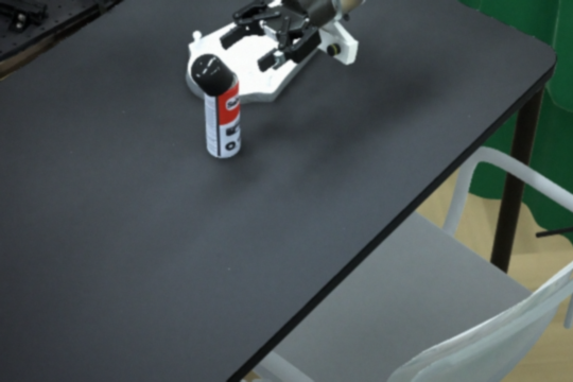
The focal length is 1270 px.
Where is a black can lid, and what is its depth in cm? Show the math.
Location: (222, 79)
Endpoints: (196, 59), (227, 90)
Span in pixels = √((227 - 196)² + (90 - 59)²) = 44 px
Physical span ≈ 6.4 cm
Distance from the camera = focal length · physical span / span in pixels = 1270 · 6.4 / 44 = 184.7 cm
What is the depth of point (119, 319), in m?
1.756
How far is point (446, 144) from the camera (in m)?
2.032
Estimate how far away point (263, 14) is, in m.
1.942
